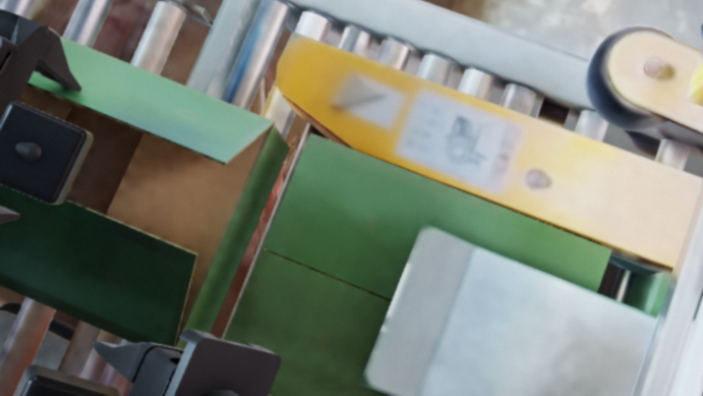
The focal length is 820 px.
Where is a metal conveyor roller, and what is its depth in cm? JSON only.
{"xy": [276, 15], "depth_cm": 73.1}
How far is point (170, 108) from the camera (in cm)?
58.1
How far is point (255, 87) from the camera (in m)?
0.73
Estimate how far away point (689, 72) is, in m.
0.62
